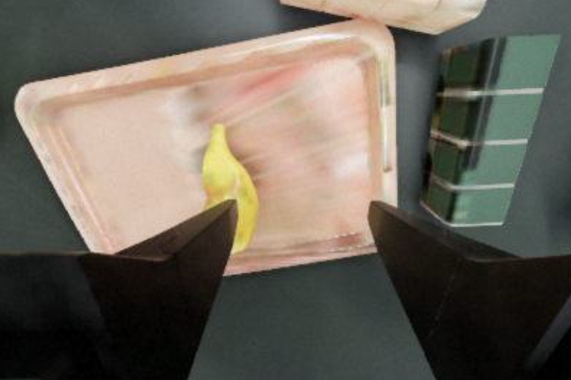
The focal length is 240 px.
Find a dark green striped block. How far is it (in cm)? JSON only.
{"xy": [479, 106], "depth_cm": 11.6}
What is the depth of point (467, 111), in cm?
12.0
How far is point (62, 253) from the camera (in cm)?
3.4
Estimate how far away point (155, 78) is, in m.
0.133
